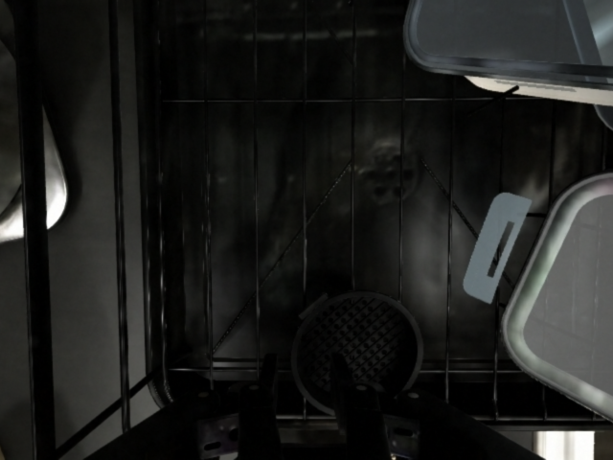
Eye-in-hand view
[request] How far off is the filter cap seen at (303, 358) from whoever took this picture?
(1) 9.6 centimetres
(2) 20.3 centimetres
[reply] 2
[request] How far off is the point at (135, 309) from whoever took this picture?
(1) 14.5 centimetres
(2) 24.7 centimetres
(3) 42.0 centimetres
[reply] 2
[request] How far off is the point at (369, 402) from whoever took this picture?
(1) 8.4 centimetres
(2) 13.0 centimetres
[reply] 2
